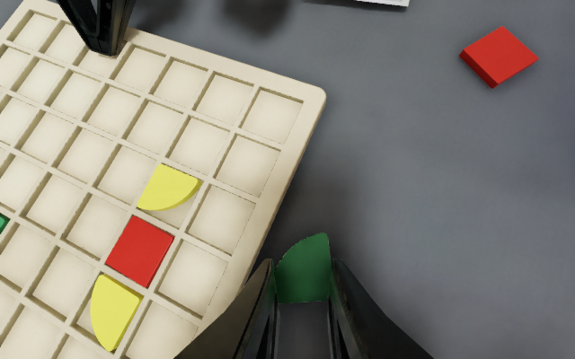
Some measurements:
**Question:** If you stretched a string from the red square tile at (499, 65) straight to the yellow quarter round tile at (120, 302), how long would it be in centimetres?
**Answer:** Looks like 21.5 cm.

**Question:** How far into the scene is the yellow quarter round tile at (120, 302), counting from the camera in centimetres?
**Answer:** Roughly 11.4 cm from the viewpoint.

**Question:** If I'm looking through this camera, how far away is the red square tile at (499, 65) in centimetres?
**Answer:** Somewhere near 12.5 cm.

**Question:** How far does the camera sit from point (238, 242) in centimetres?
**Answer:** Somewhere near 11.7 cm.

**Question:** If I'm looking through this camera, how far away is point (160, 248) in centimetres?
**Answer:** I'd say 11.8 cm.

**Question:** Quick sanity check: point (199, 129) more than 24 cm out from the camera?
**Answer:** No.

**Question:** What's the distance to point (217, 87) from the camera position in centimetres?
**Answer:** 14.3 cm.

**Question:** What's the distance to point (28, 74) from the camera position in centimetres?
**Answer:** Close to 16.0 cm.

